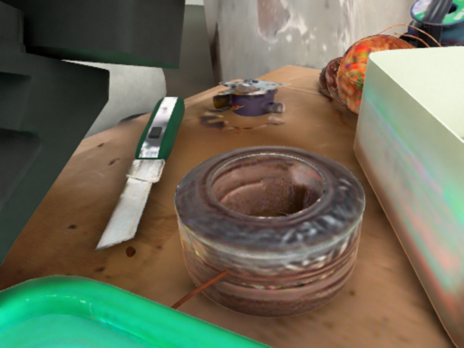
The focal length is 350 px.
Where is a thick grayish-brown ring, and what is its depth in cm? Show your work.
Location: (291, 281)
Edges: (179, 232), (360, 232)
Size in pixels = 360 - 179 = 181 px
True size ≈ 7.4 cm
Depth = focal length × true size / size in pixels = 350 × 7.4 / 181 = 14.3 cm
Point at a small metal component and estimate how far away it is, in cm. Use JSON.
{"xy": [259, 96], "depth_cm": 31.3}
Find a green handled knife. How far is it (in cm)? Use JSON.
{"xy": [127, 221], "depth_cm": 19.4}
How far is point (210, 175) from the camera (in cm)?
17.2
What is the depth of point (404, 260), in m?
0.17
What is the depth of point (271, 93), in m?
0.32
